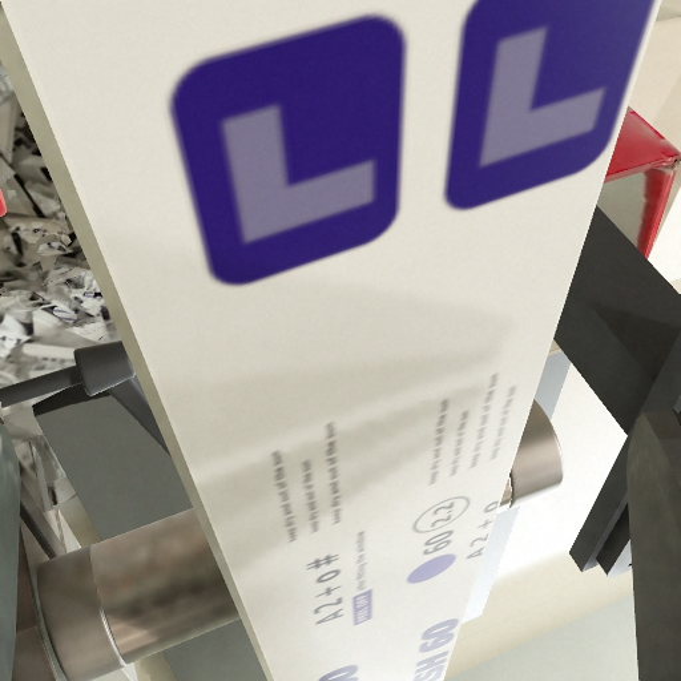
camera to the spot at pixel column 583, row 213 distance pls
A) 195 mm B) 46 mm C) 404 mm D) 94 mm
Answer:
D)
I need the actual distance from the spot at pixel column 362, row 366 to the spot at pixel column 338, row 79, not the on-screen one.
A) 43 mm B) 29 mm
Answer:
A)
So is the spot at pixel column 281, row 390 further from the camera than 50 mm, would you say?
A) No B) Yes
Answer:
B)
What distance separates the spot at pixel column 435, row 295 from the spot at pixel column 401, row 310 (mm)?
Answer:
5 mm
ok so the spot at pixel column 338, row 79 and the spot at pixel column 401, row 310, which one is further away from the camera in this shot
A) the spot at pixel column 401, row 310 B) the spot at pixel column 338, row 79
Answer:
A)
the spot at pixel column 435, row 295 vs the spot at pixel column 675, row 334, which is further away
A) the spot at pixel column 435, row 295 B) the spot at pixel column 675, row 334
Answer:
B)
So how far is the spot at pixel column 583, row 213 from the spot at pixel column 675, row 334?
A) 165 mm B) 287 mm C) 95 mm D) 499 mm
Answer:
B)
